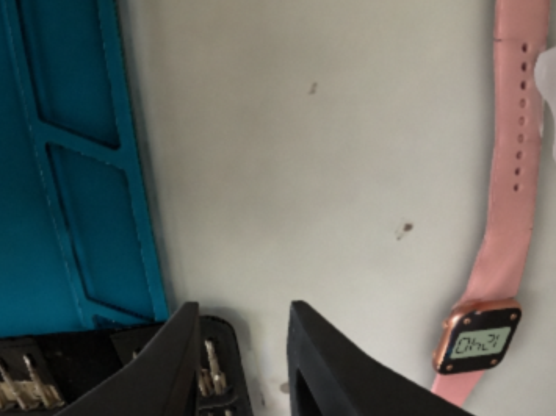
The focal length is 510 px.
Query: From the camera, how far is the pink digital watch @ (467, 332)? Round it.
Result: 8 inches
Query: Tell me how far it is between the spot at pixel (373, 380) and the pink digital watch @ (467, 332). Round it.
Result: 6 inches
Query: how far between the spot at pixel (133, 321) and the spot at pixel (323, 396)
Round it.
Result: 5 inches
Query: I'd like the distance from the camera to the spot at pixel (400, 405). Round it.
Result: 2 inches
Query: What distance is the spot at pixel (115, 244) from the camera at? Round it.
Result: 7 inches
